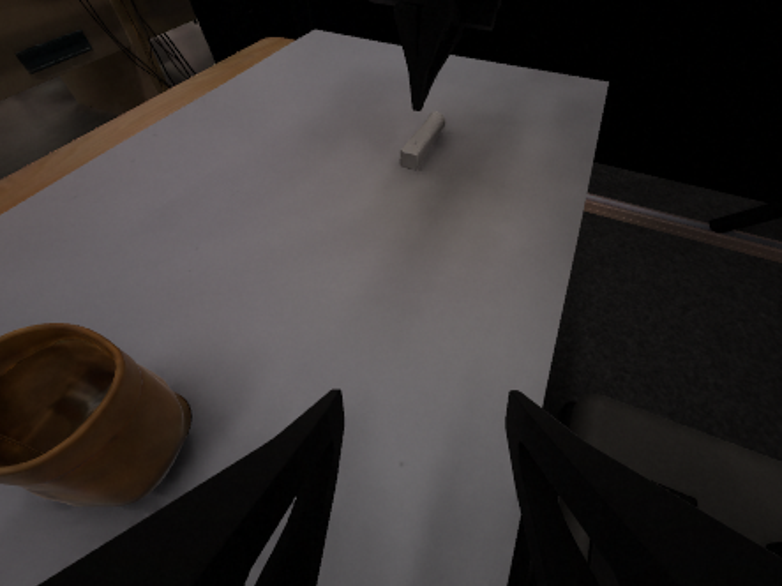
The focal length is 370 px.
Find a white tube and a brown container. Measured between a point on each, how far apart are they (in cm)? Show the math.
White tube: at (419, 150), depth ≈ 38.5 cm
Brown container: at (55, 442), depth ≈ 20.8 cm
Difference across the image ≈ 30.9 cm
Depth difference = 38.5 - 20.8 = 17.7 cm
Distance = √(difference across the image² + depth difference²) = √(30.9² + 17.7²) = 35.6 cm
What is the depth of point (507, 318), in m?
0.28
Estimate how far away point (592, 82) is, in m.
0.54
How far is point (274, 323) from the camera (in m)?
0.27
